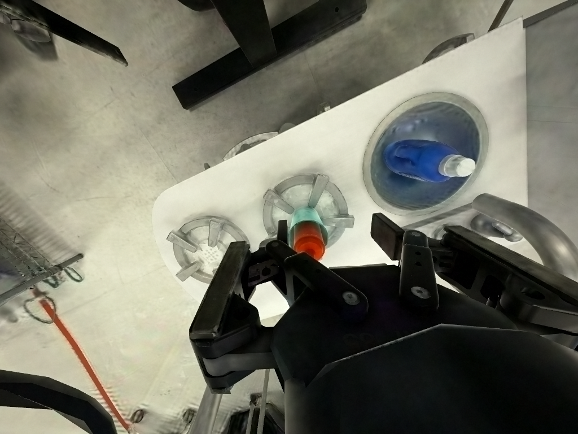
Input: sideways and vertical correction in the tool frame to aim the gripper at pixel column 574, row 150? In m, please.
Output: 0.287 m to the right, 0.055 m up
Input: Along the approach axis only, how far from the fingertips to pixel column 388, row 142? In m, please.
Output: 0.183 m
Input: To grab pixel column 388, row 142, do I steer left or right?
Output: right
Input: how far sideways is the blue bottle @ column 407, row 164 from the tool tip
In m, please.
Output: 0.131 m to the right
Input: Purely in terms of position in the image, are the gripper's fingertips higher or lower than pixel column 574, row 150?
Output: lower
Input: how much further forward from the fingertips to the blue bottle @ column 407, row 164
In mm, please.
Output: 118 mm
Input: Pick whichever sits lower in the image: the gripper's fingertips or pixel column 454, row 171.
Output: the gripper's fingertips
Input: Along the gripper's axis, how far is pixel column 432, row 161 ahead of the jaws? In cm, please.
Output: 8.0 cm
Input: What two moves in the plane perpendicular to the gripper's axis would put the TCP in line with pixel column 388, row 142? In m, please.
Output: 0.132 m to the right, 0.059 m up
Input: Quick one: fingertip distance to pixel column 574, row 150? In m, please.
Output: 0.300 m
